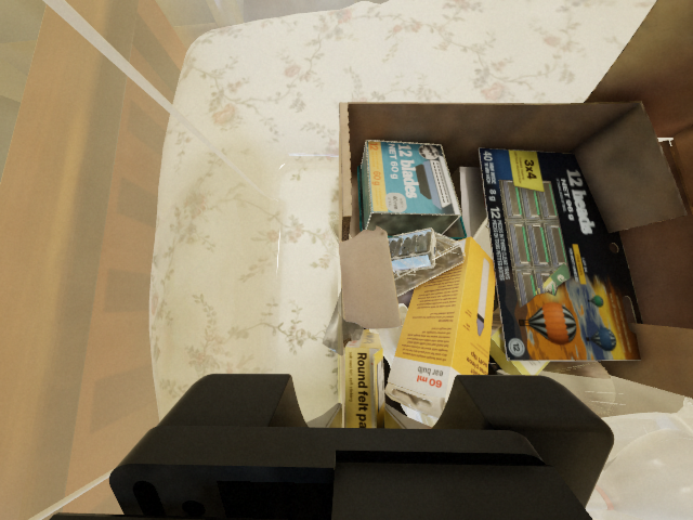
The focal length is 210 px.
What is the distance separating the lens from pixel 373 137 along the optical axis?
0.675 ft

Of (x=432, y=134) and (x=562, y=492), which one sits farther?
(x=432, y=134)

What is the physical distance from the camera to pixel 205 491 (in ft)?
0.10

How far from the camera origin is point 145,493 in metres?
0.03

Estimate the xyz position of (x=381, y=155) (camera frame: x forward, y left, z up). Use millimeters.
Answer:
(202, -33, 99)

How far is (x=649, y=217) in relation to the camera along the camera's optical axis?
0.571 ft

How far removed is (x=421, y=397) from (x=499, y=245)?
14.9 centimetres

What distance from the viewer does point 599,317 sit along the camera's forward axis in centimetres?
18.5

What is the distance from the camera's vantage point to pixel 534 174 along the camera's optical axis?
21.3 centimetres

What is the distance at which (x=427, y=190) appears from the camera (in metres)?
0.19

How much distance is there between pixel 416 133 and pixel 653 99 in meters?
0.19

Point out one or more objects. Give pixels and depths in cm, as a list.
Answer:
- yellow package (363, 376): 12.8 cm
- razor cartridge tray (448, 252): 16.9 cm
- dark razor pack (560, 299): 18.7 cm

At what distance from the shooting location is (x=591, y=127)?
19.4cm

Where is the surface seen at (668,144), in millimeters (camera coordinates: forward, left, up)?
(214, -323, 116)

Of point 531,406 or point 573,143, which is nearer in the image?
point 531,406

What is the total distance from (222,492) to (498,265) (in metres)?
0.22

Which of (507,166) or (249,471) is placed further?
(507,166)
